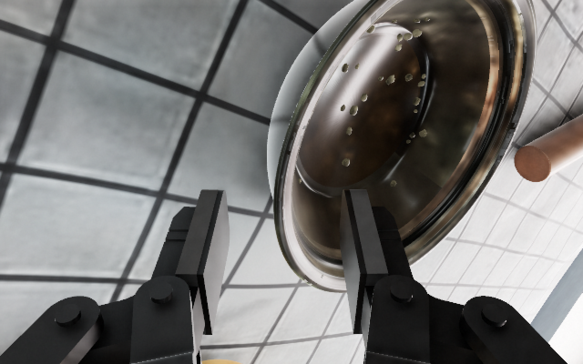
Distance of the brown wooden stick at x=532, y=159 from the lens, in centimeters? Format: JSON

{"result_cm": 31.2}

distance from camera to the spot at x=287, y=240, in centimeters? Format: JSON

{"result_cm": 15.4}

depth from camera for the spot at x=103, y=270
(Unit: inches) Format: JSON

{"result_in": 6.6}

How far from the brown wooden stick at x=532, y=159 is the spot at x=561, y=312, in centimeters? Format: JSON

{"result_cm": 45.9}

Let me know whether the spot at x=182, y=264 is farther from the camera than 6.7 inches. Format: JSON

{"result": false}

